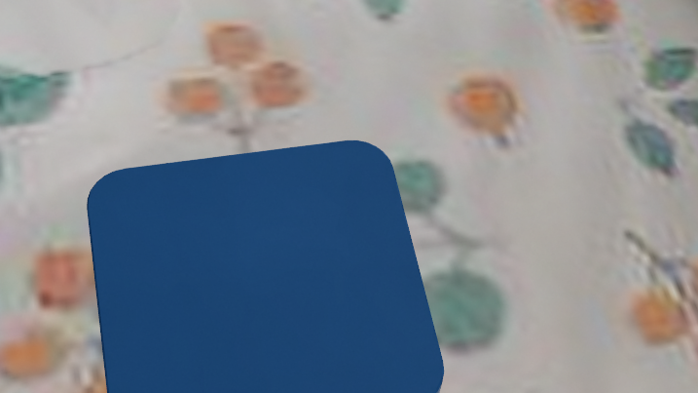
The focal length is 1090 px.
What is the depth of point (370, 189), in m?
0.224
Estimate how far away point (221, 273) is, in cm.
21.2
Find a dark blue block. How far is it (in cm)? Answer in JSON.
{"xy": [269, 301], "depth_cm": 21.0}
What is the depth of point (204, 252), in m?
0.214
